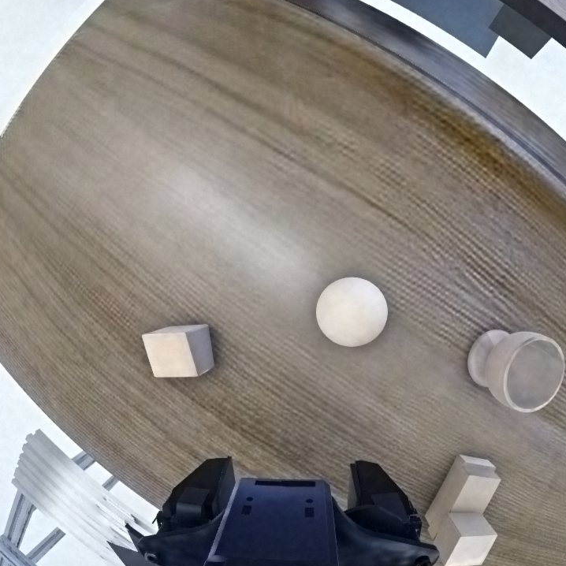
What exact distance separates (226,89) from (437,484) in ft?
1.12

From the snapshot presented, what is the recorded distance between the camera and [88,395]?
0.819ft

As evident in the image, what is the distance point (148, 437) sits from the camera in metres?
0.25

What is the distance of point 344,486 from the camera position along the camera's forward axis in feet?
0.77

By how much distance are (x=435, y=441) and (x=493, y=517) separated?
10.9 cm

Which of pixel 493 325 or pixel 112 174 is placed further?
pixel 112 174

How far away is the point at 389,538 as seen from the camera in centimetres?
9.2

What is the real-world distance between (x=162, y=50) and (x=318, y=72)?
0.438 ft

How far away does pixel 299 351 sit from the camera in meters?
0.24

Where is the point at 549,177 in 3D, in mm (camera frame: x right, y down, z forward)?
(211, -81, 223)

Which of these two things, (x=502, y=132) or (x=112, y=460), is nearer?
(x=502, y=132)

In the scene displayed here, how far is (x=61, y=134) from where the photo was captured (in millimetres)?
253

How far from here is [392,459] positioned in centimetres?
23.3

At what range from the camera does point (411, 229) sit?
0.761 ft

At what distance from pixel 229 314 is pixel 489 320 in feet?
0.60

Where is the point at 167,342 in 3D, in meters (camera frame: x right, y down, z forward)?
(-0.067, 0.035, 0.200)
